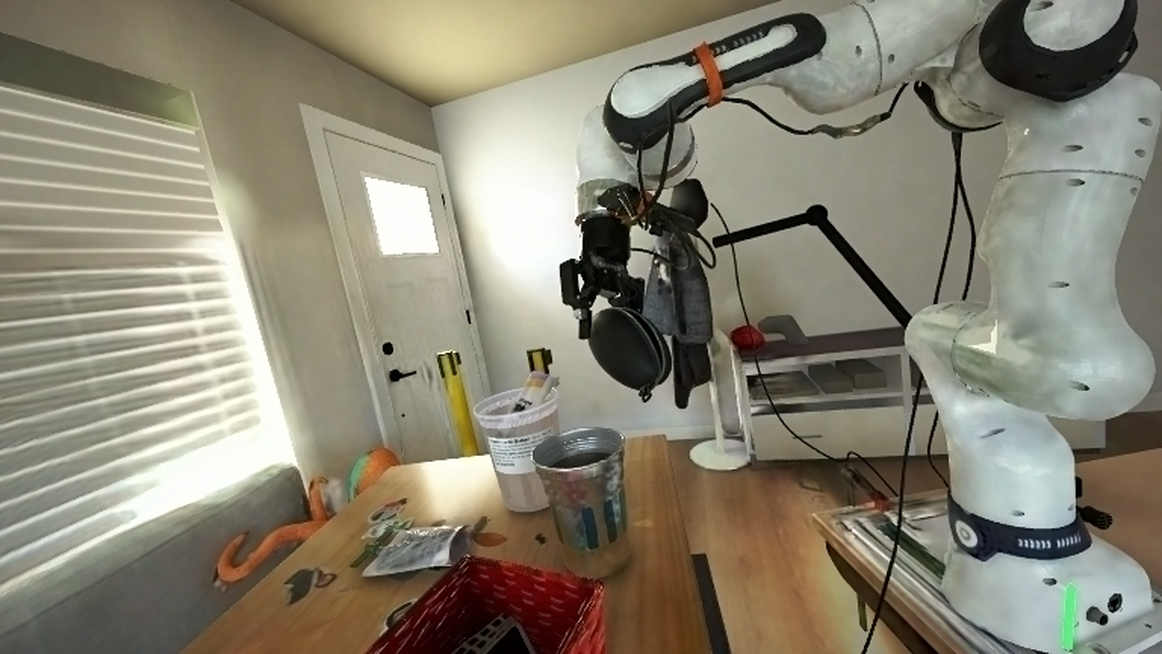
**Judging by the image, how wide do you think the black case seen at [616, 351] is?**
3.3 inches

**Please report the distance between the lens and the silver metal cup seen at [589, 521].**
16.2 inches

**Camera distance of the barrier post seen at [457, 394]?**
72.0 inches

